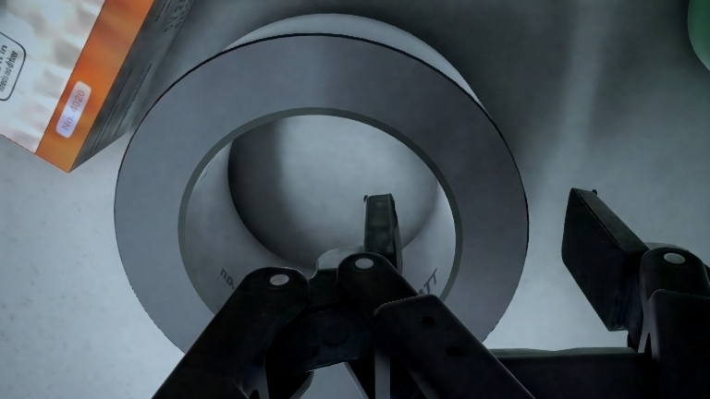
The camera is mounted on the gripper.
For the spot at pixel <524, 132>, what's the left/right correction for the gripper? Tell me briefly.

Just about 22 millimeters right.

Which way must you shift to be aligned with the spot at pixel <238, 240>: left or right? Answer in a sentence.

The answer is left.

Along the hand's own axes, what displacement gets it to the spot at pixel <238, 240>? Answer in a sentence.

Shift 79 millimeters left, 20 millimeters down and 25 millimeters forward.

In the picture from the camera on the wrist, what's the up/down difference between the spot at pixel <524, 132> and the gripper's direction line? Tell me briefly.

Approximately 18 millimeters up.

